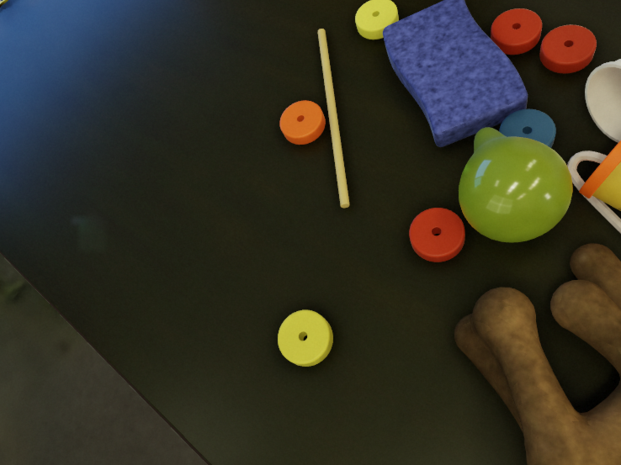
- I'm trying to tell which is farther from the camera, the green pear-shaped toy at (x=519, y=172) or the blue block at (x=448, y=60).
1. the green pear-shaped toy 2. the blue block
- 2
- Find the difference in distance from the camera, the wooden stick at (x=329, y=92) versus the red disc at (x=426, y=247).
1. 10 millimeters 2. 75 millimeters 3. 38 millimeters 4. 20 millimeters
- 2
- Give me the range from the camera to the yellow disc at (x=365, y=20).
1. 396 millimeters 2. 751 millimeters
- 1
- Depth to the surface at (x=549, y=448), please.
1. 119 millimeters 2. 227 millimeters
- 2
